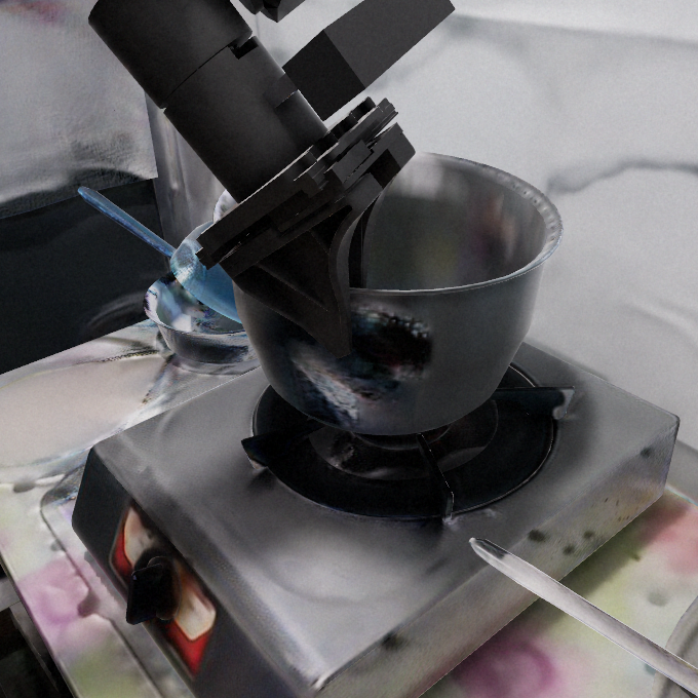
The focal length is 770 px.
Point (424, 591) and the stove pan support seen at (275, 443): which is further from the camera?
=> The stove pan support seen at (275, 443).
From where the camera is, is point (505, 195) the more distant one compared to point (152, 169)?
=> No.
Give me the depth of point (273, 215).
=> ~36.2 cm.
